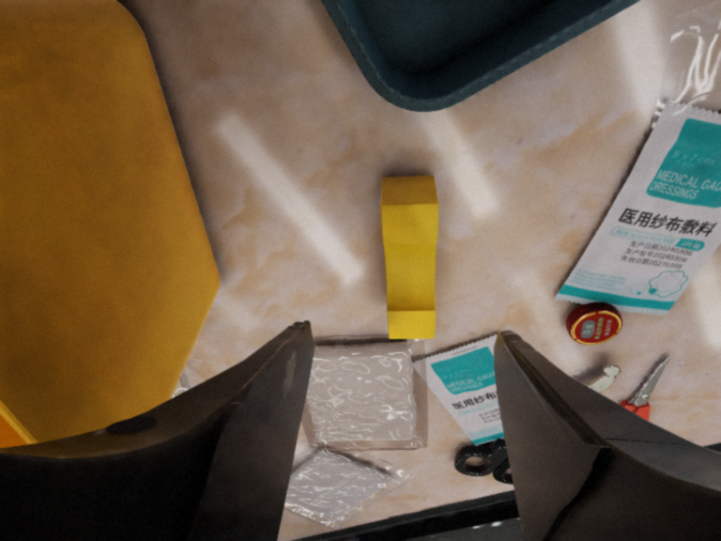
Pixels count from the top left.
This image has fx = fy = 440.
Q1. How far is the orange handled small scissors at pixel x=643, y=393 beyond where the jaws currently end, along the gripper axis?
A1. Estimated 43 mm.

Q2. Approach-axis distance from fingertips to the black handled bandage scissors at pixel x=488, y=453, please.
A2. Approximately 23 mm.

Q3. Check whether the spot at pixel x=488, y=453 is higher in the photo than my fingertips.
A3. No.

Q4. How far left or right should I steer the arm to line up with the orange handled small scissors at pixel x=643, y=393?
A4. My estimate is 158 mm to the right.

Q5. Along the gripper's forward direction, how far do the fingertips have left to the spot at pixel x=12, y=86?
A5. 17 mm in the pointing direction.

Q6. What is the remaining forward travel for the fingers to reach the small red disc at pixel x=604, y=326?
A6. Roughly 52 mm.

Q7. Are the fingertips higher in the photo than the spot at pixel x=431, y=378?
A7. Yes.

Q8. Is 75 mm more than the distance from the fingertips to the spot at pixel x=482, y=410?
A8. No

